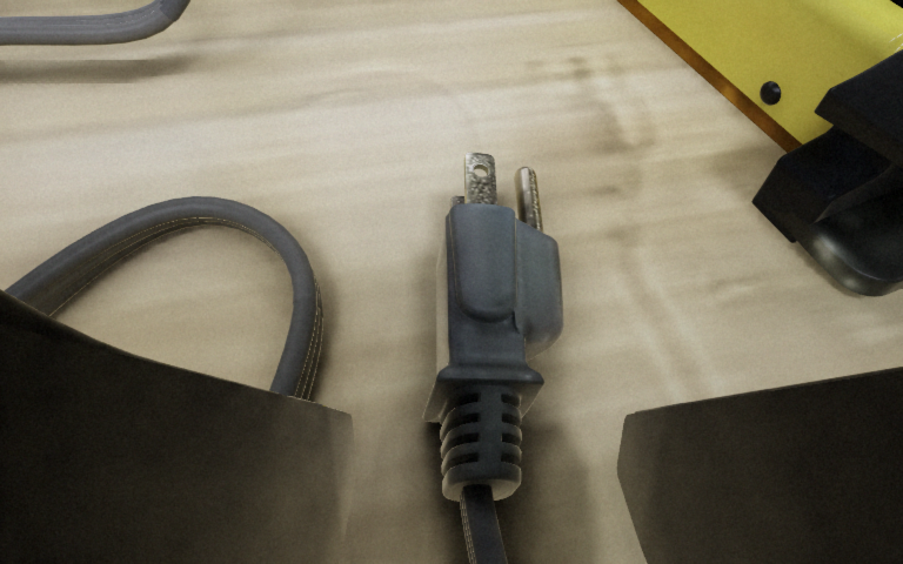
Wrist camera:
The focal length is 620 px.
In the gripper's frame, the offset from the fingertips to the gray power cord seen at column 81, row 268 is 7.9cm left, 1.1cm up and 3.7cm forward.
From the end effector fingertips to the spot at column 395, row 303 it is 4.3cm.
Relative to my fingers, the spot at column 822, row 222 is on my right.
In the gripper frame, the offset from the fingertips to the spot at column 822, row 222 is 7.8cm right, 1.3cm up and 5.7cm forward.
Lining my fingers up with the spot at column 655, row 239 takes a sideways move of 4.2cm right.
